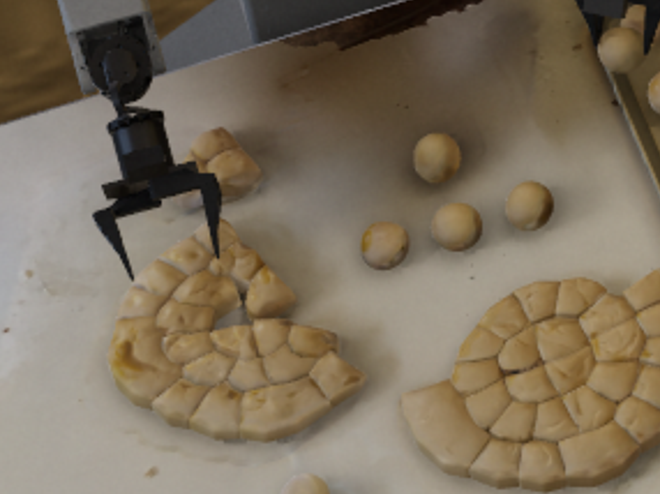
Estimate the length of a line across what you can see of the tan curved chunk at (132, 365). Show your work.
Actual span ≈ 5.8 cm
Opposite edges: (113, 376), (162, 351)
Span in the image = √((162 - 113)² + (376 - 351)²) = 55 px
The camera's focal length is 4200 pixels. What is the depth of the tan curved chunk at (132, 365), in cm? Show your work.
Distance = focal length · actual span / span in the image = 4200 · 5.8 / 55 = 442.9 cm
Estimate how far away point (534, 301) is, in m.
4.449
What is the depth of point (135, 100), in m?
4.473
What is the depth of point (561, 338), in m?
4.426
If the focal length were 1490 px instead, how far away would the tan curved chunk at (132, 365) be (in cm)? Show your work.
Distance = focal length · actual span / span in the image = 1490 · 5.8 / 55 = 157.1 cm
